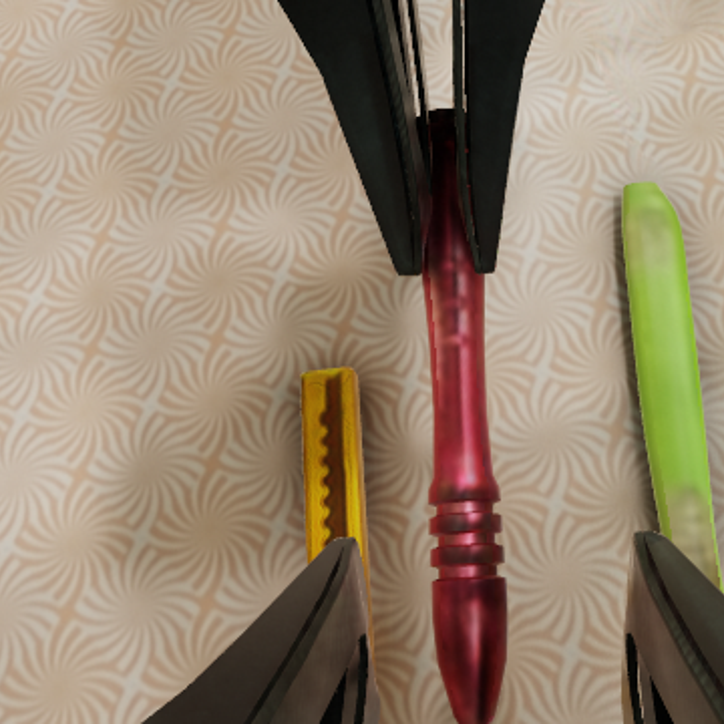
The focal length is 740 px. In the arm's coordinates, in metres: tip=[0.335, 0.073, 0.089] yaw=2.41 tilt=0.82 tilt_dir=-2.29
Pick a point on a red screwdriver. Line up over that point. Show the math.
Red screwdriver: pixel (453, 336)
Where the gripper would land: (492, 578)
Offset right in the image ≈ -0.004 m
Offset up in the image ≈ 0.036 m
Image right, in the arm's axes = (cos(yaw), sin(yaw)) = (cos(2.41), sin(2.41)) = (-0.744, 0.668)
Image up, in the arm's axes = (-sin(yaw), cos(yaw)) = (-0.668, -0.744)
Move = offset right × image right + offset up × image up = -0.004 × (-0.744, 0.668) + 0.036 × (-0.668, -0.744) = (-0.021, -0.029) m
Target = tip + move = (0.335, 0.073) + (-0.021, -0.029) = (0.314, 0.044) m
Distance to move = √((-0.021)² + (-0.029)²) = 0.036 m
Already lined up (within 0.02 m)? 0.036 ≥ 0.02, so no
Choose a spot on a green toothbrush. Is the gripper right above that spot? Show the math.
Green toothbrush: pixel (650, 270)
Where the gripper would land: (492, 578)
Offset right in the image ≈ 0.041 m
Offset up in the image ≈ 0.074 m
Image right, in the arm's axes = (cos(yaw), sin(yaw)) = (cos(2.41), sin(2.41)) = (-0.744, 0.668)
Image up, in the arm's axes = (-sin(yaw), cos(yaw)) = (-0.668, -0.744)
Move = offset right × image right + offset up × image up = 0.041 × (-0.744, 0.668) + 0.074 × (-0.668, -0.744) = (-0.080, -0.028) m
Target = tip + move = (0.335, 0.073) + (-0.080, -0.028) = (0.255, 0.045) m
Distance to move = √((-0.080)² + (-0.028)²) = 0.085 m
Lined up (within 0.02 m)? 0.085 ≥ 0.02, so no
